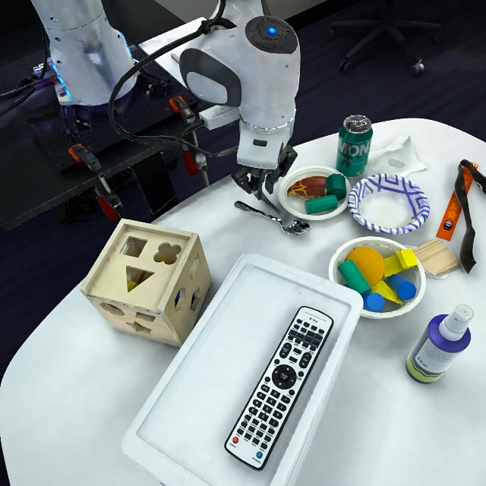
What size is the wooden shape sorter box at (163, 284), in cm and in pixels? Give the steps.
Physical span ~ 19.2 cm
Edges: (98, 257), (203, 300)
Span in the image = sqrt((203 - 98)**2 + (300 - 257)**2) = 113 px
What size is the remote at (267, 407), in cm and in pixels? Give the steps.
Physical span ~ 20.5 cm
Edges: (241, 462), (317, 309)
Span in the image = sqrt((317 - 241)**2 + (462 - 309)**2) = 171 px
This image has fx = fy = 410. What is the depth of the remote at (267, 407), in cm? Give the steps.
Depth = focal length * physical span / span in the image = 410 * 20.5 / 171 = 49.2 cm
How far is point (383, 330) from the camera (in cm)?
67.7
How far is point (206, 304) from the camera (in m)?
0.737
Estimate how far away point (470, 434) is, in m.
0.577
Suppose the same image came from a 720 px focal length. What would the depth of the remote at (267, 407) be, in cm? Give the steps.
Depth = focal length * physical span / span in the image = 720 * 20.5 / 171 = 86.3 cm
